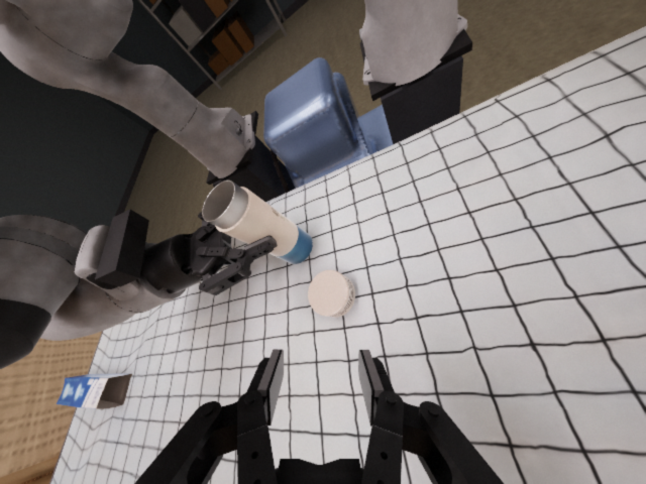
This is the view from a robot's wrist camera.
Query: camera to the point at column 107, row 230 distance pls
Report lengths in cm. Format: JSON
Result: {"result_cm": 25.2}
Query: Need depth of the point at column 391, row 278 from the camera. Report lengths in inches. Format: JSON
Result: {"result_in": 11.1}
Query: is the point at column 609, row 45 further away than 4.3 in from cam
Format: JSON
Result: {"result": true}
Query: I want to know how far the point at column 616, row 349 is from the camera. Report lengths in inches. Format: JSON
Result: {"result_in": 6.9}
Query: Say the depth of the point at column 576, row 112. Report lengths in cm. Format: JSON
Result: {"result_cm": 24.8}
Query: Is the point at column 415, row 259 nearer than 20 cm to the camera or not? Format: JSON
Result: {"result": false}
